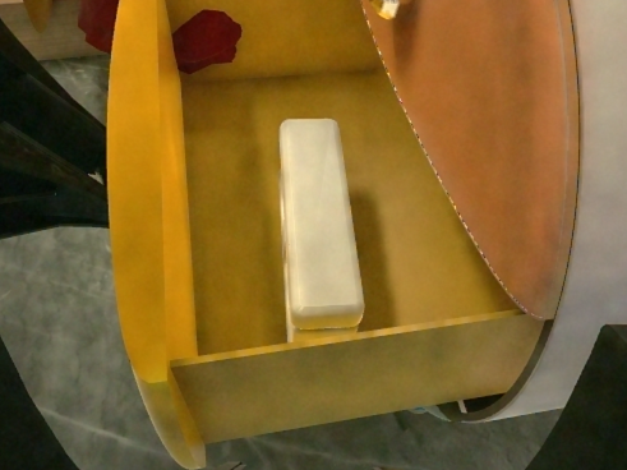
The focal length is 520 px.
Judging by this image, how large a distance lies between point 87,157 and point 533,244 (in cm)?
18.6

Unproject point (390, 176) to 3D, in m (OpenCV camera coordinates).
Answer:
(0.041, -0.031, 0.280)

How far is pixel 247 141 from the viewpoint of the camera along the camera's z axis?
0.290 metres

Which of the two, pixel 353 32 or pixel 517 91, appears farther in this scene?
pixel 353 32

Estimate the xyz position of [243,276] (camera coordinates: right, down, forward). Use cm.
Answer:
(-3.2, 1.9, 23.7)

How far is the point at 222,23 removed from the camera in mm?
290

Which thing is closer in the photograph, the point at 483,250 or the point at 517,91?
the point at 517,91

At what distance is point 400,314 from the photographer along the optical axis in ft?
0.754

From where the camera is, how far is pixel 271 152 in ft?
0.938

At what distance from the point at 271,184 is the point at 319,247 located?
0.077 metres

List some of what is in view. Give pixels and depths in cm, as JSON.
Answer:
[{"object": "white elongated block", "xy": [307, 203], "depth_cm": 21.7}]

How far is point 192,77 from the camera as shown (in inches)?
12.42

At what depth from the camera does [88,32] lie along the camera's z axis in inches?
13.16

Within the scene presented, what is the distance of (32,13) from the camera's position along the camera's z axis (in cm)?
37.1

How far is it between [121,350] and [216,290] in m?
0.124

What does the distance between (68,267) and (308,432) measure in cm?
19.5

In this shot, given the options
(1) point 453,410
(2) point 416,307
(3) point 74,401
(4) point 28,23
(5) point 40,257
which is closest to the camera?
(1) point 453,410

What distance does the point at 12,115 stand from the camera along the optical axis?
0.206 metres
